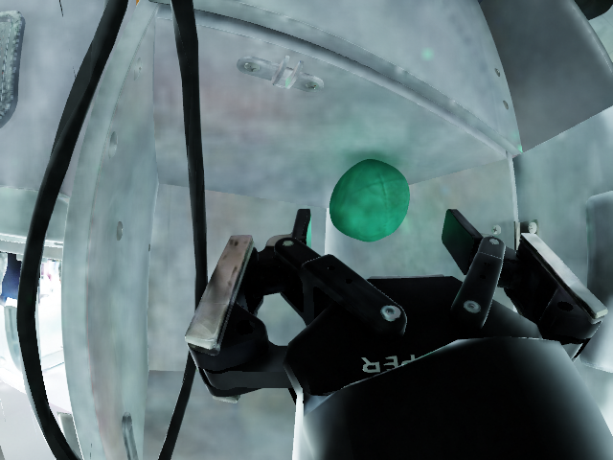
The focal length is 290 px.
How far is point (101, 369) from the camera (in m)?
0.07
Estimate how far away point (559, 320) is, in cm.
6.8
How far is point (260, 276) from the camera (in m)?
0.12
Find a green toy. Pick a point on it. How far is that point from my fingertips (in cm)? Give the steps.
Where the fingertips would meet: at (377, 214), depth ≈ 17.3 cm
Green toy: at (358, 203), depth ≈ 20.1 cm
Forward = object depth - fingertip depth = 20.1 - 17.3 = 2.8 cm
Right of the fingertips ≈ -0.6 cm
Down from the fingertips ≈ -0.9 cm
Distance = sqrt(forward^2 + right^2 + down^2) = sqrt(2.8^2 + (-0.6)^2 + (-0.9)^2) = 3.0 cm
